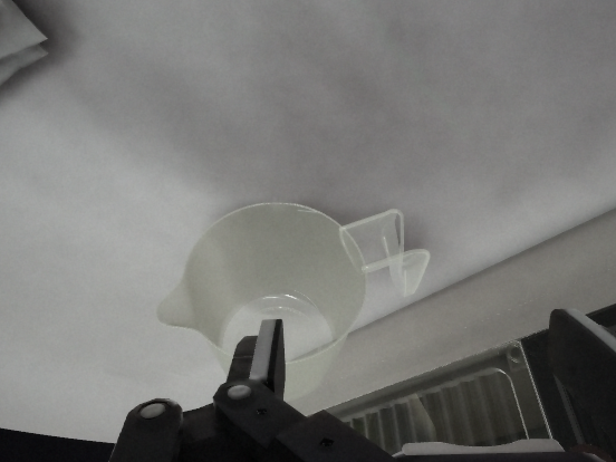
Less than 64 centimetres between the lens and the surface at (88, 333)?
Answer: Yes
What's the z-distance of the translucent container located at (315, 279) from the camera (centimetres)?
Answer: 27.3
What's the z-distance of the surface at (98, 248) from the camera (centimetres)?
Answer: 25.8
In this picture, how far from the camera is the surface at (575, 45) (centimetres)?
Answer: 17.0
